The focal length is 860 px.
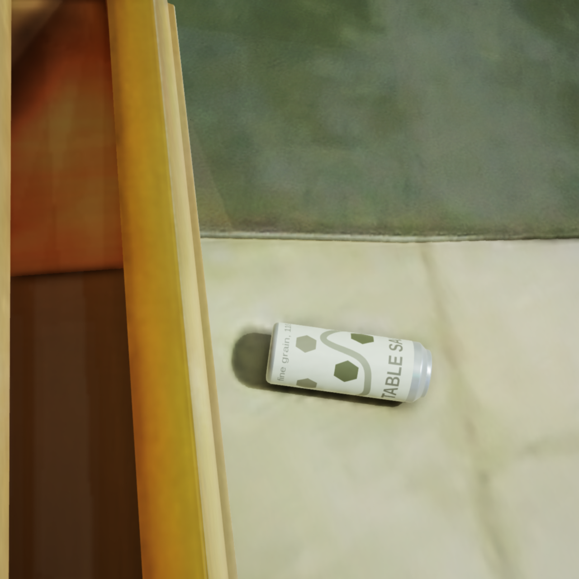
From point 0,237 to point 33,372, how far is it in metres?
0.255

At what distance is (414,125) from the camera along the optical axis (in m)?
0.636

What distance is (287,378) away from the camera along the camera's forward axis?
512mm

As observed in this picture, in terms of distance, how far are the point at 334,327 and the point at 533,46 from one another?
0.302 meters

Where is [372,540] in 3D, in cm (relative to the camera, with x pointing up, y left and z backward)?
(-14.4, -4.8, -49.5)

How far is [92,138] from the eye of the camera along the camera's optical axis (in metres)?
0.287

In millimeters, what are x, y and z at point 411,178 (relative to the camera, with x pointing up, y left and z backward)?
(79, -87, -613)

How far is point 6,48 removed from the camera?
11.1 cm

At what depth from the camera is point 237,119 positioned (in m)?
0.623

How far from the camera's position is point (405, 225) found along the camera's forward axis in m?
0.593

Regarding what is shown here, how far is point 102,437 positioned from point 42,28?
156 millimetres

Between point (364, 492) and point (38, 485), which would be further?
point (364, 492)

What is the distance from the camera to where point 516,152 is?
633 millimetres

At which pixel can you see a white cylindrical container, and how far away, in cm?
(320, 358), 50.7 cm

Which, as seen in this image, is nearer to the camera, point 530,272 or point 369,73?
point 530,272

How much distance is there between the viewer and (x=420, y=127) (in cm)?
63.6

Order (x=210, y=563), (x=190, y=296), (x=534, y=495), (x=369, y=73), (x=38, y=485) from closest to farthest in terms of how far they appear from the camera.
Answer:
(x=210, y=563) → (x=190, y=296) → (x=38, y=485) → (x=534, y=495) → (x=369, y=73)

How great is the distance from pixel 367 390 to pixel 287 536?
0.096 metres
